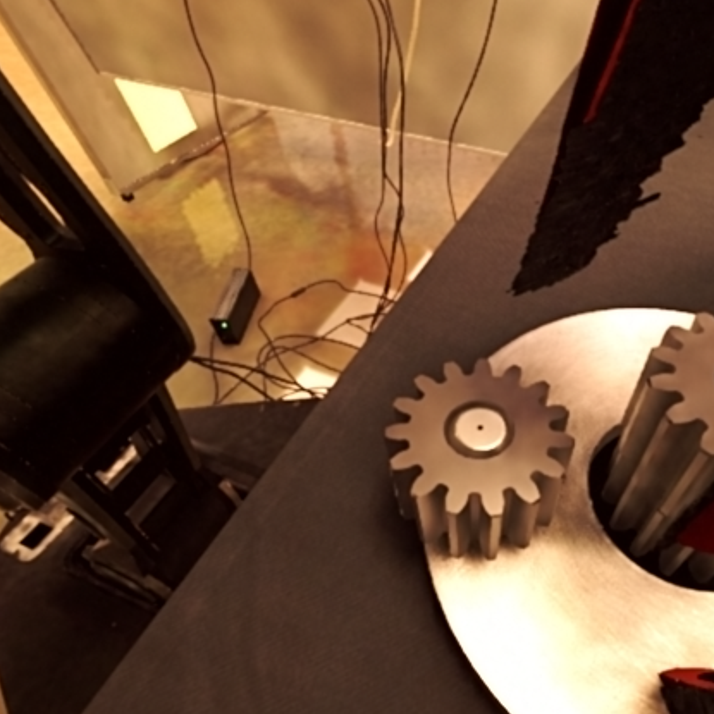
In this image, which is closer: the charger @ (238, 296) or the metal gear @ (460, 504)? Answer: Between the charger @ (238, 296) and the metal gear @ (460, 504), the one that comes first in depth is the metal gear.
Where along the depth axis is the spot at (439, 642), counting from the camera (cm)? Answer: The range from the camera to the spot at (439, 642) is 11.0cm.
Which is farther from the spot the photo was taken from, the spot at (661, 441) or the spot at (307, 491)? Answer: Between the spot at (661, 441) and the spot at (307, 491), the object deeper in the scene is the spot at (307, 491).
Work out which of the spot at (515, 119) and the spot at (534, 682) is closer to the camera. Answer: Depth-wise, of the spot at (515, 119) and the spot at (534, 682), the nearer is the spot at (534, 682).
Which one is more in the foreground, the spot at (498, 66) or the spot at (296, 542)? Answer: Out of the spot at (498, 66) and the spot at (296, 542), closest to the camera is the spot at (296, 542).
